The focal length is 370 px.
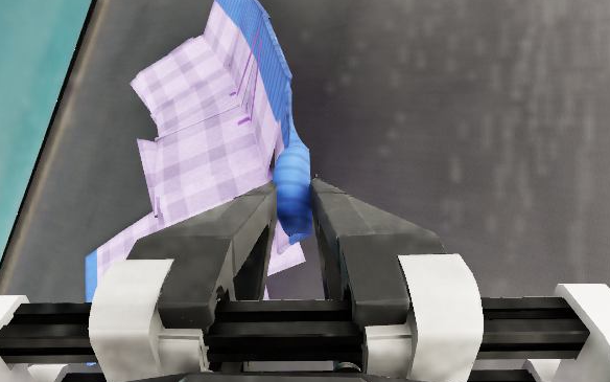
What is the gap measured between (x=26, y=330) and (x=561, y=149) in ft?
0.867

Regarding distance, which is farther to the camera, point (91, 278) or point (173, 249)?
point (91, 278)

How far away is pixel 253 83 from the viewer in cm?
28.8

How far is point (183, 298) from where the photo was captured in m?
0.079

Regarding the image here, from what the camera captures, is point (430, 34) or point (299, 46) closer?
point (430, 34)

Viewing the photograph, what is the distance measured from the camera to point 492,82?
0.833 feet

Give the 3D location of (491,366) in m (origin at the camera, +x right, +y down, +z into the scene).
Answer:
(0.107, 0.100, 0.219)

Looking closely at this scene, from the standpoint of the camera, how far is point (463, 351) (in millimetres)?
77

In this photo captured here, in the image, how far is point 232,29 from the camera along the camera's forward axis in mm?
358

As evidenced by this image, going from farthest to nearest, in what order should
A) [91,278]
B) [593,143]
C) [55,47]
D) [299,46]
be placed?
[55,47], [91,278], [299,46], [593,143]

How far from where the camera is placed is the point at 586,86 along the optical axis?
8.88 inches

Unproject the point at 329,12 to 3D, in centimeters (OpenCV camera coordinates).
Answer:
(2.3, -16.7, 34.3)

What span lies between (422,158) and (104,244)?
367 millimetres

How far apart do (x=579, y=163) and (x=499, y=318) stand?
178 mm

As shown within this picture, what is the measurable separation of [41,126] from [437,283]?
0.633 m

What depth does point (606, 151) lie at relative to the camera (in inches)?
8.42

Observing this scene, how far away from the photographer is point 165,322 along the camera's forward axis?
8.1 cm

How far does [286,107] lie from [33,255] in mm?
516

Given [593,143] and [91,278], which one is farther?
[91,278]

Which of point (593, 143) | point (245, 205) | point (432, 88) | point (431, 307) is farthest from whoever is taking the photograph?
point (432, 88)

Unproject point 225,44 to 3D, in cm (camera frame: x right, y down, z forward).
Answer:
(-8.1, -14.8, 36.9)

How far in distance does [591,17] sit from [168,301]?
0.290 m

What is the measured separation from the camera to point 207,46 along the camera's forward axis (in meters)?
0.403
